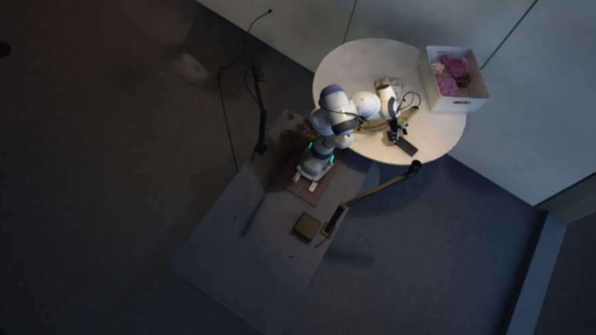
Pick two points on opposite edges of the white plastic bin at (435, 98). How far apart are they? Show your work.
Real size ≈ 41.5 cm
Opposite edges: (444, 46), (462, 112)
Size in the image = √((462 − 444)² + (112 − 46)²) = 68 px
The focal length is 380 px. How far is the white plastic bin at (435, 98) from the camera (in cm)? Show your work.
Distance from the camera = focal length × real size ÷ size in the image = 380 × 41.5 ÷ 68 = 231.9 cm
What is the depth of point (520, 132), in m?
2.733
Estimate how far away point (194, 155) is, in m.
3.165
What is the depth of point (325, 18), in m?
3.133
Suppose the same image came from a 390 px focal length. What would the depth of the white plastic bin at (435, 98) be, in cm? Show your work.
Distance from the camera = focal length × real size ÷ size in the image = 390 × 41.5 ÷ 68 = 238.0 cm
